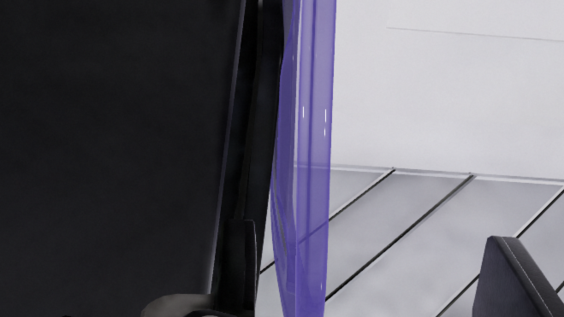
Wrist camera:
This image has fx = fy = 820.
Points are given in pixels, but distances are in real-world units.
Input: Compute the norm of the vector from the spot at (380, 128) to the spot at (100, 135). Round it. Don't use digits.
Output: forty-five centimetres
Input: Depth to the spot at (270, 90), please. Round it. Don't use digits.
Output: twenty-seven centimetres
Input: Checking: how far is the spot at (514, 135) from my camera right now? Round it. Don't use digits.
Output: sixty-five centimetres
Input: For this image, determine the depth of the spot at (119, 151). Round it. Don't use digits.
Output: twenty-one centimetres
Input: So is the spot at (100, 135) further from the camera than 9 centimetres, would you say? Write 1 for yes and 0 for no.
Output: 1
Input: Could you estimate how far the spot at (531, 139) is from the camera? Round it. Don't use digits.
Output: sixty-five centimetres
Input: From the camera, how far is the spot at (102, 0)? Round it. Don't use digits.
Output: eighteen centimetres
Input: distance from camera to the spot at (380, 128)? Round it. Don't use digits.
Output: sixty-four centimetres
